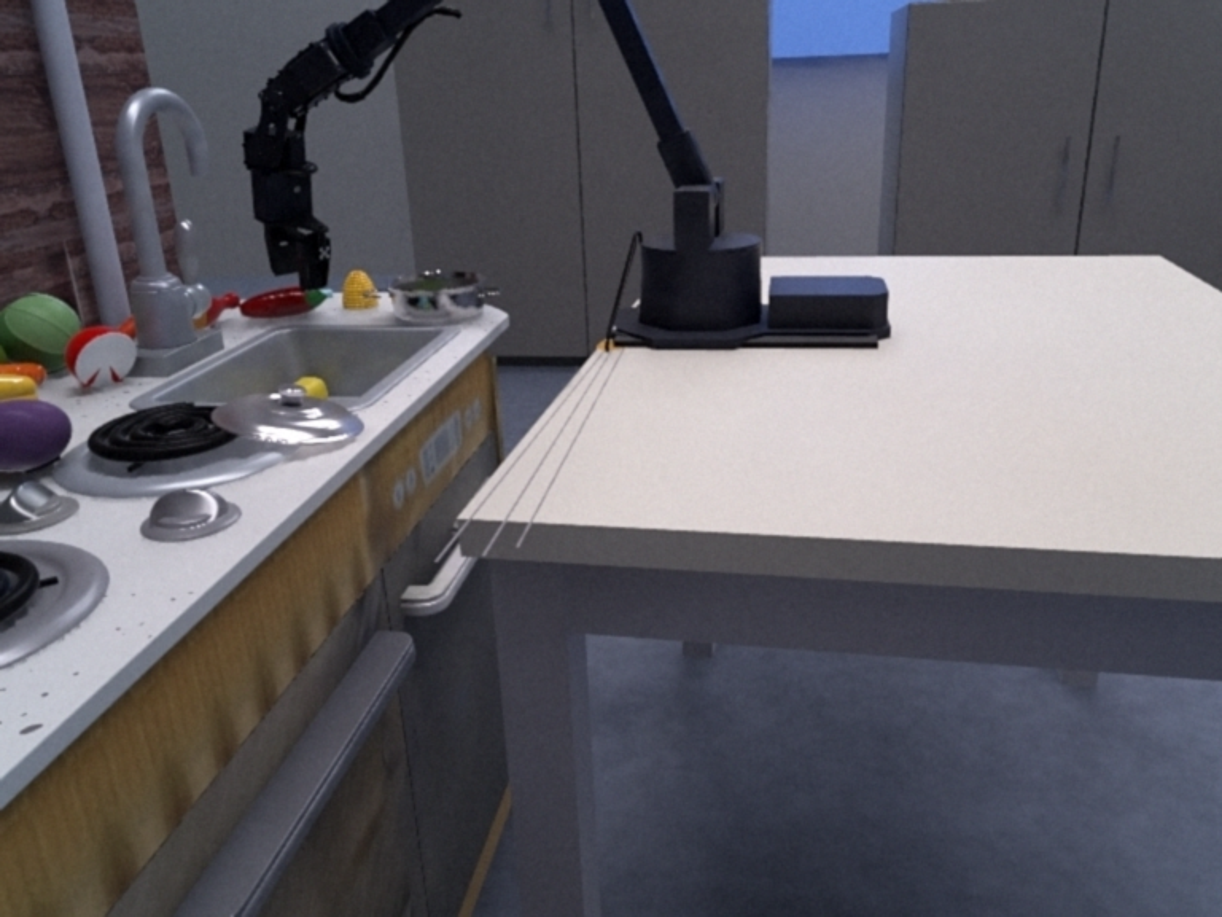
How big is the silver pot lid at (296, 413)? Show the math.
Physical size ≈ 9.1 cm
Edge pixels: (212, 413), (354, 413)
Apparent size = 354 − 212 = 142 px
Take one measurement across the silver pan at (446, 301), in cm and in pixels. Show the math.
Physical size ≈ 12.2 cm
Edge pixels: (364, 296), (483, 296)
Apparent size = 483 − 364 = 119 px
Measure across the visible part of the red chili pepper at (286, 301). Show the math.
Physical size ≈ 8.7 cm
Edge pixels: (239, 310), (327, 295)
Apparent size = √((327 − 239)² + (310 − 295)²) = 89 px
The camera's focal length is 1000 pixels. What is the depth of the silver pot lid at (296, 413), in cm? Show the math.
Depth = focal length × physical size / apparent size = 1000 × 9.1 / 142 = 64.1 cm
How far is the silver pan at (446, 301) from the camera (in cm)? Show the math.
Depth = focal length × physical size / apparent size = 1000 × 12.2 / 119 = 102.5 cm
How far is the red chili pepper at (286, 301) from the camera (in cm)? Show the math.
Depth = focal length × physical size / apparent size = 1000 × 8.7 / 89 = 97.8 cm
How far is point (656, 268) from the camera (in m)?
0.822
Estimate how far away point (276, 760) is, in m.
0.561
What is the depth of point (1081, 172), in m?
2.220
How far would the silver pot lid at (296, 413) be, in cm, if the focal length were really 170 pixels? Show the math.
Depth = focal length × physical size / apparent size = 170 × 9.1 / 142 = 10.9 cm
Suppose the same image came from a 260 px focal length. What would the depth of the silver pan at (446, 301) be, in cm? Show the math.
Depth = focal length × physical size / apparent size = 260 × 12.2 / 119 = 26.7 cm
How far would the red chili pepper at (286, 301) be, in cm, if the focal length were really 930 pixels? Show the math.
Depth = focal length × physical size / apparent size = 930 × 8.7 / 89 = 90.9 cm
